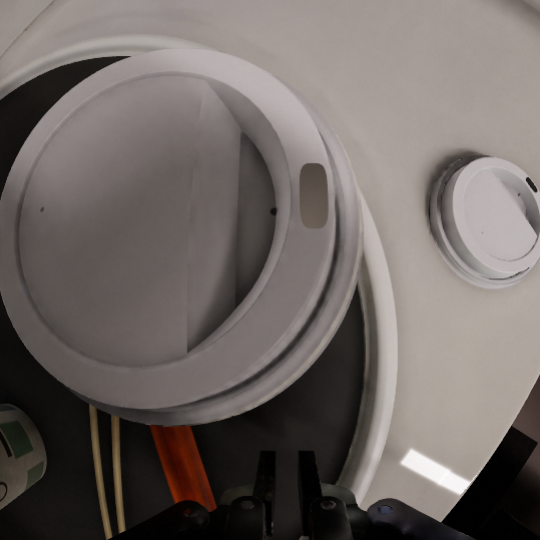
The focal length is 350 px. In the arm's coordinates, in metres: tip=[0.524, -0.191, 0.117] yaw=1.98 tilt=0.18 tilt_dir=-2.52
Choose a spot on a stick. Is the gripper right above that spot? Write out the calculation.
Stick: pixel (116, 435)
Going straight down, the gripper lands at: (288, 445)
Error right in the image ≈ -0.097 m
Error up in the image ≈ -0.002 m
Image right, in the arm's axes = (cos(yaw), sin(yaw)) = (cos(1.98), sin(1.98)) = (-0.398, 0.917)
Image up, in the arm's axes = (-sin(yaw), cos(yaw)) = (-0.917, -0.398)
Move = error right × image right + error up × image up = -0.097 × (-0.398, 0.917) + (-0.002) × (-0.917, -0.398) = (0.040, -0.088) m
New position = tip + move = (0.524, -0.191) + (0.040, -0.088) = (0.564, -0.279) m
Length of the move = √(0.040² + (-0.088)²) = 0.097 m
Lined up (within 0.02 m)? 0.097 ≥ 0.02, so no
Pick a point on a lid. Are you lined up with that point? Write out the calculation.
Lid: pixel (497, 244)
Going straight down, the gripper lands at: (288, 445)
Error right in the image ≈ 0.125 m
Error up in the image ≈ 0.108 m
Image right, in the arm's axes = (cos(yaw), sin(yaw)) = (cos(1.98), sin(1.98)) = (-0.398, 0.917)
Image up, in the arm's axes = (-sin(yaw), cos(yaw)) = (-0.917, -0.398)
Move = error right × image right + error up × image up = 0.125 × (-0.398, 0.917) + 0.108 × (-0.917, -0.398) = (-0.149, 0.072) m
New position = tip + move = (0.524, -0.191) + (-0.149, 0.072) = (0.375, -0.119) m
Length of the move = √((-0.149)² + 0.072²) = 0.165 m
Lined up (within 0.02 m)? 0.165 ≥ 0.02, so no
